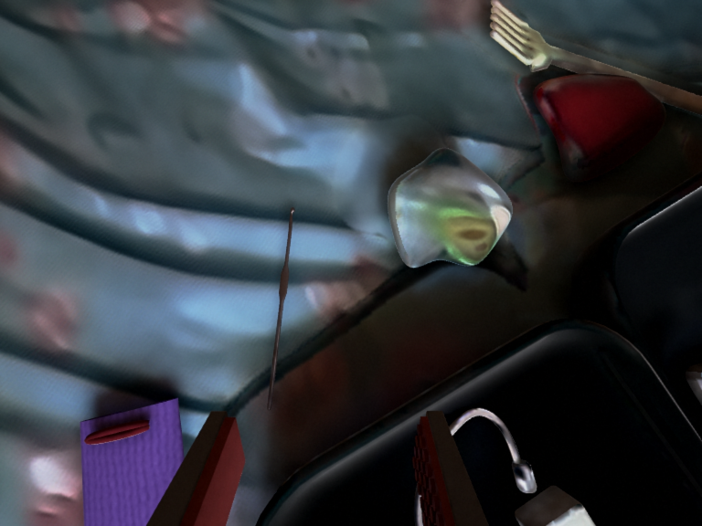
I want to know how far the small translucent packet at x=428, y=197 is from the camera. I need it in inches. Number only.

8.3

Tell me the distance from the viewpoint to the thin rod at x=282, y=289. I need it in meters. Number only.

0.217

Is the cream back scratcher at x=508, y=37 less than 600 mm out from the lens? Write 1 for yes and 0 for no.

1

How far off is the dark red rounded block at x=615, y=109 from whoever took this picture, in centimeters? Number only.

23.2

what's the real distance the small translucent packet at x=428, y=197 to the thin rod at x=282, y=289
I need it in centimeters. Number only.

11.7

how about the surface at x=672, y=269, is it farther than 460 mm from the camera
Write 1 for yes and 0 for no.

0

